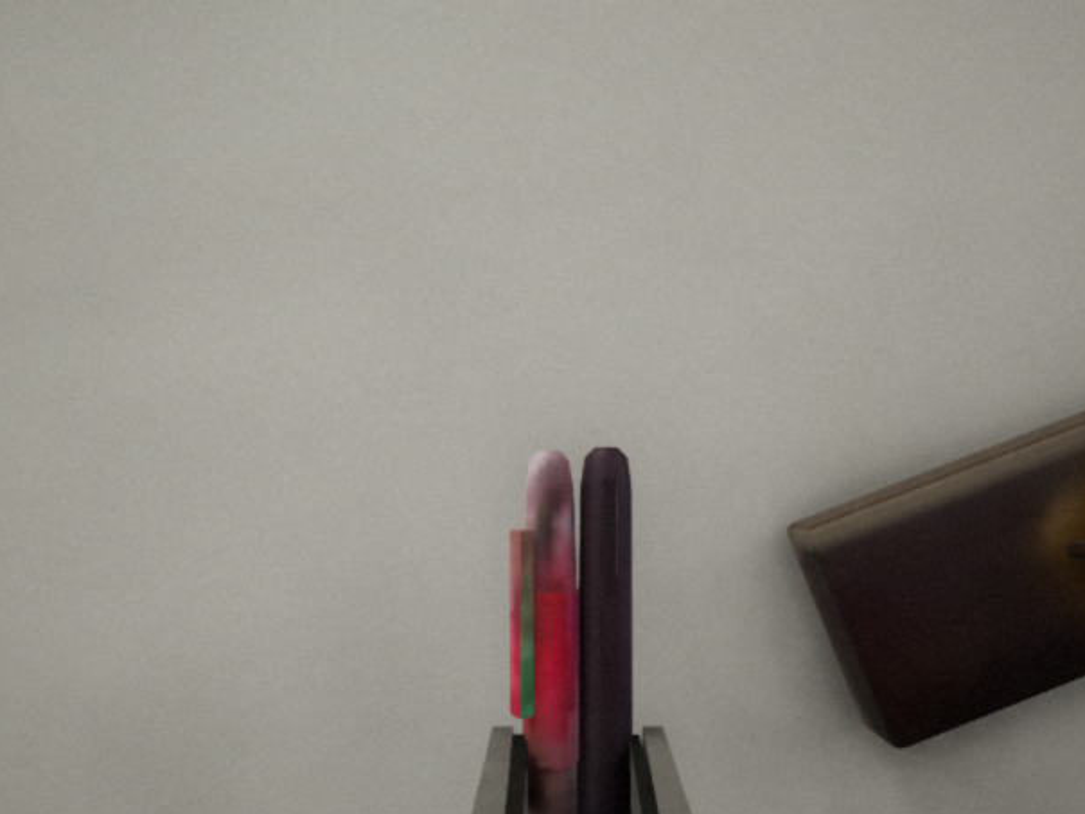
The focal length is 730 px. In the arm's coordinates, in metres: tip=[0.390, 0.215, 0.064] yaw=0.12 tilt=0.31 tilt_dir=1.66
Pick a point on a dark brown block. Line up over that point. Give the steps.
Dark brown block: at (970, 631)
Where the gripper would land: (570, 689)
Offset right in the picture ≈ 0.098 m
Offset up in the picture ≈ 0.019 m
Picture right, in the arm's axes = (cos(yaw), sin(yaw)) = (cos(0.12), sin(0.12)) = (0.993, 0.120)
Picture up, in the arm's axes = (-sin(yaw), cos(yaw)) = (-0.120, 0.993)
Move = offset right × picture right + offset up × picture up = 0.098 × (0.993, 0.120) + 0.019 × (-0.120, 0.993) = (0.095, 0.031) m
Target = tip + move = (0.390, 0.215) + (0.095, 0.031) = (0.485, 0.246) m
Distance to move = √(0.095² + 0.031²) = 0.100 m
Lined up before moving (within 0.02 m)? 0.100 ≥ 0.02, so no
